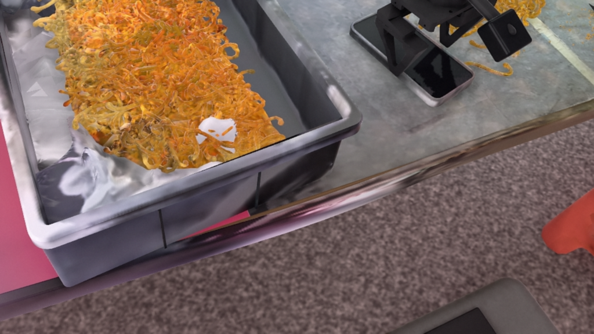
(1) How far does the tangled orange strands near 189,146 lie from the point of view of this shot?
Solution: Approx. 0.526 meters
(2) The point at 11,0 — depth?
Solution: Approx. 0.653 meters
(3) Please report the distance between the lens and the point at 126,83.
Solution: Approx. 0.564 meters
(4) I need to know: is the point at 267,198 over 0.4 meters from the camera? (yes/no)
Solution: Yes
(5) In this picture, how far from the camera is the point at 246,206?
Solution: Approx. 0.559 meters
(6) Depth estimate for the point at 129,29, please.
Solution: Approx. 0.604 meters
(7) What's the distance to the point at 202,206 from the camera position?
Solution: Approx. 0.516 meters
